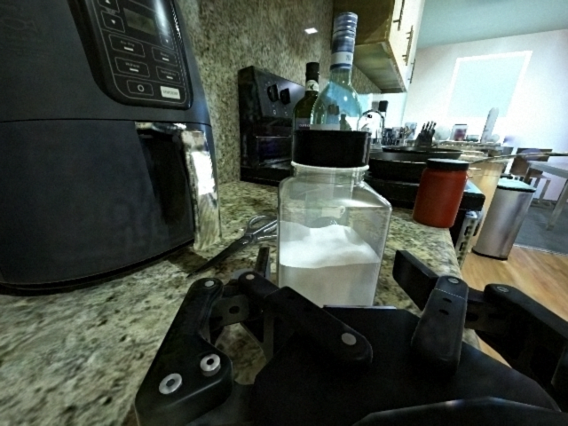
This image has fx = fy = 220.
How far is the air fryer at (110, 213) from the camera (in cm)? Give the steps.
Real span: about 15.1 cm
Edge pixels: (110, 120), (110, 270)
Apparent span = 270 - 120 = 150 px
Depth = focal length * real span / apparent span = 220 * 15.1 / 150 = 22.1 cm
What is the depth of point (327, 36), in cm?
115.1
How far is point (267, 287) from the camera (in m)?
0.101
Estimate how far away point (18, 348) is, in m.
0.176
